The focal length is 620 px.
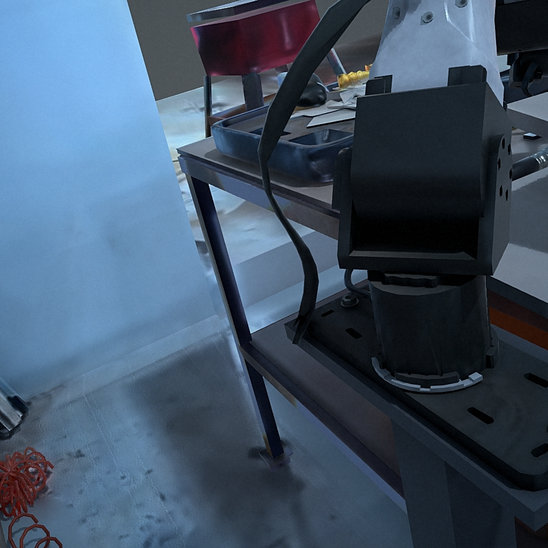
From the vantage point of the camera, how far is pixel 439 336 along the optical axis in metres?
0.319

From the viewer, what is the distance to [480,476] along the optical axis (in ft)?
0.954

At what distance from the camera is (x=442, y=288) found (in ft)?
1.021

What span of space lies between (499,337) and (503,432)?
9.5 cm

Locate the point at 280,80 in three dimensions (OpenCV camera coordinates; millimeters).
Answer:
(12, -337, 1079)

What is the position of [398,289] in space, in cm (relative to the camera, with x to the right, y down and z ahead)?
(6.4, 0.8, 32.0)

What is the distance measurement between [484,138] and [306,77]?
0.094m

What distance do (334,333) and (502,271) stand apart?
0.449ft

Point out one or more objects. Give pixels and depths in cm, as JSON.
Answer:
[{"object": "reddish coiled hose", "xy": [9, 533], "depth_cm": 140.9}, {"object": "light grey offcut", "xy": [351, 116], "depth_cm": 89.4}]

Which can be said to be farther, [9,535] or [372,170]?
[9,535]

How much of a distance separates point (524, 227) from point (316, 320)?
19.9 centimetres

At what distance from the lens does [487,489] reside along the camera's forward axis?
290 mm

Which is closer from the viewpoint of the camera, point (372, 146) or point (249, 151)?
point (372, 146)

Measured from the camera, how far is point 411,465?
1.332ft

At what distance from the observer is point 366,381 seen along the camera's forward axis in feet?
1.209

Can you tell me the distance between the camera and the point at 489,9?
0.328m

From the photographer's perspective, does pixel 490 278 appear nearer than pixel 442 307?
No

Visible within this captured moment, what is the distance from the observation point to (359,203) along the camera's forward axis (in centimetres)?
32.5
